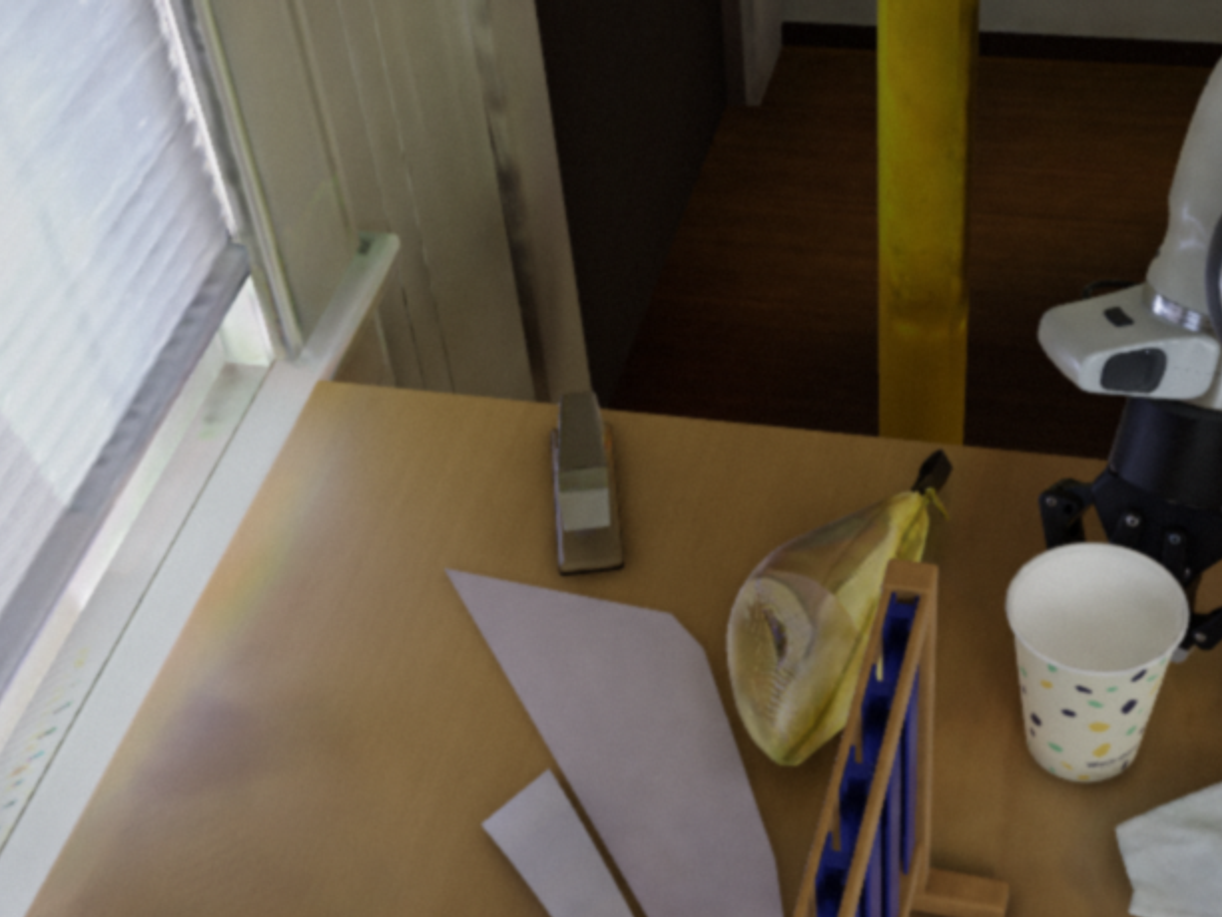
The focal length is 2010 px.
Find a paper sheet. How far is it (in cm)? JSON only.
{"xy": [654, 742], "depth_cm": 114.3}
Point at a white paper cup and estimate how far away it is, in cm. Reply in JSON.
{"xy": [1123, 601], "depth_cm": 107.1}
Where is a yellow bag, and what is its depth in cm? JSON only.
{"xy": [826, 601], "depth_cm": 113.6}
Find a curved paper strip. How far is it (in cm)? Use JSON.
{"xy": [551, 848], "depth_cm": 108.7}
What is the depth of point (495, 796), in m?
1.134
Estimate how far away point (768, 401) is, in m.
2.423
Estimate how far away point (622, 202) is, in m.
2.389
